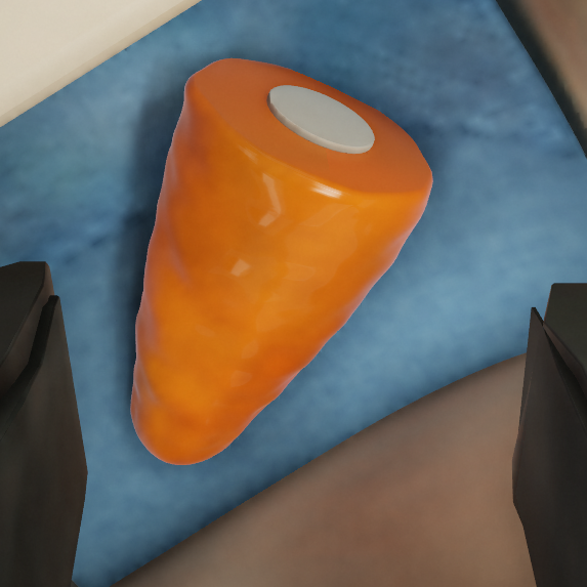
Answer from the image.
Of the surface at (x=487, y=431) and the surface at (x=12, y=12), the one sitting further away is the surface at (x=487, y=431).
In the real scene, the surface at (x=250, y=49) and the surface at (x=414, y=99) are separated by 0.02 m, point to point.
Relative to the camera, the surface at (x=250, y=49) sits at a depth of 0.12 m.
